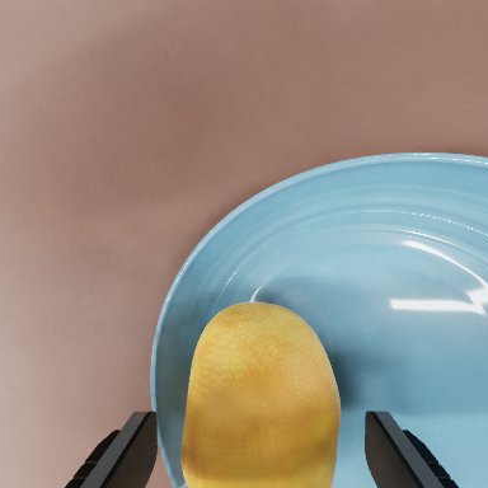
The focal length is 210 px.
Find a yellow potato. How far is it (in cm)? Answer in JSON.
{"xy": [285, 389], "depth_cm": 6.6}
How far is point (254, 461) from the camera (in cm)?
6.4
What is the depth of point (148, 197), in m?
0.136
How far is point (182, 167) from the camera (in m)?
0.128
